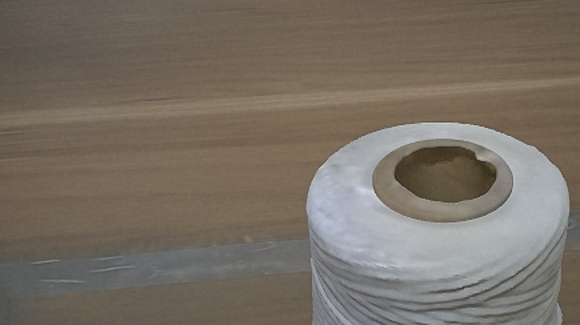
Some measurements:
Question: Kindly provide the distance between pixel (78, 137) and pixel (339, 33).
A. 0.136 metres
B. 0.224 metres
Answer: A. 0.136 metres

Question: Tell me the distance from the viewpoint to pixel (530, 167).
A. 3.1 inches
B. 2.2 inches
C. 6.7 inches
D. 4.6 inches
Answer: C. 6.7 inches

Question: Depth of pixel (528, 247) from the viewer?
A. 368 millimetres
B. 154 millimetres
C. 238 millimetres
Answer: B. 154 millimetres

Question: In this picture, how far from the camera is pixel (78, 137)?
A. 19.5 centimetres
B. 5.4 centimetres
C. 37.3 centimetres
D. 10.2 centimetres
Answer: C. 37.3 centimetres

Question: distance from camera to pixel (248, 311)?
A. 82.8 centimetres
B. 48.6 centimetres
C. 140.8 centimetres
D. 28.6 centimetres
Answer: D. 28.6 centimetres

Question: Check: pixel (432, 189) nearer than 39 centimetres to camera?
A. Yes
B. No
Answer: A. Yes

